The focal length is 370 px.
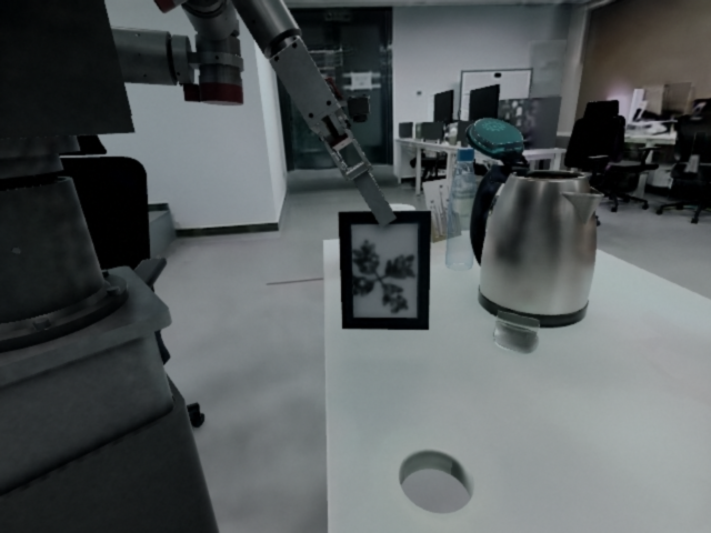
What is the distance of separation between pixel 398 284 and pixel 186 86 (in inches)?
20.34

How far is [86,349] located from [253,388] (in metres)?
1.42

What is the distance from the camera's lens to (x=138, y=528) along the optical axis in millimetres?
359

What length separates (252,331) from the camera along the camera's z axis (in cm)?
206.1

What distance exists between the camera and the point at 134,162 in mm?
1278

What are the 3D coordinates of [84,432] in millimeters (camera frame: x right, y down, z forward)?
(-230, 141, 315)

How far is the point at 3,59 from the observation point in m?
0.19

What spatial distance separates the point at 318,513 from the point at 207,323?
1383 mm

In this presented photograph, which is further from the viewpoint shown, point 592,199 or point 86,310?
point 592,199

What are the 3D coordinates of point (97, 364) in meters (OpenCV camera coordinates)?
(-0.215, 0.082, 0.309)

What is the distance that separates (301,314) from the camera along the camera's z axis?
87.33 inches

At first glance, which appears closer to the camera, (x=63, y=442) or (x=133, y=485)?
(x=63, y=442)

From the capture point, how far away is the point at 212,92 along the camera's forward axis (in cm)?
63.1

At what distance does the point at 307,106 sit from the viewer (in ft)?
1.30

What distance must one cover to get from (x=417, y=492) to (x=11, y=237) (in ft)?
3.92

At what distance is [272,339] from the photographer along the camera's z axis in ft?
6.48

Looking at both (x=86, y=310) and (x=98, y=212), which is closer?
(x=86, y=310)
